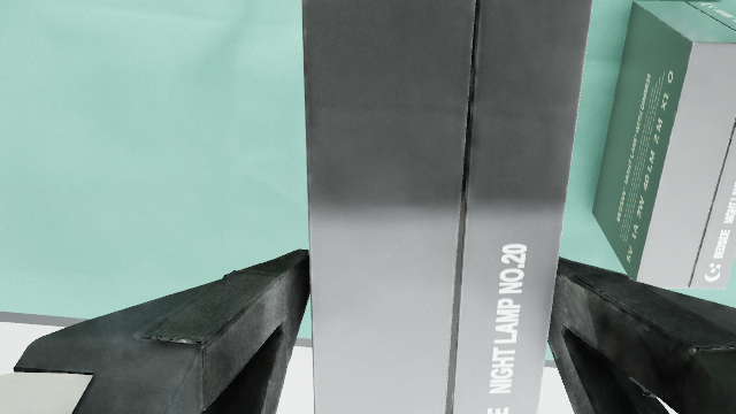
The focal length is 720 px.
Say the depth of the grey box at pixel (644, 224). Answer in cm.
It's about 39.1 cm away.
Compute the depth of point (261, 142) in camera coordinates. Answer in cm.
45.8 cm, roughly.
From where this photo was taken, how far away is point (539, 97) in cm?
Roughly 13.2 cm.
Estimate the distance from the camera to point (277, 391). Answer in cm.
I'd estimate 15.0 cm.
How far from the camera would you say point (388, 206) is in cm?
Close to 14.0 cm.
What's the camera's distance to point (698, 358) in cm?
Maybe 9.8 cm.
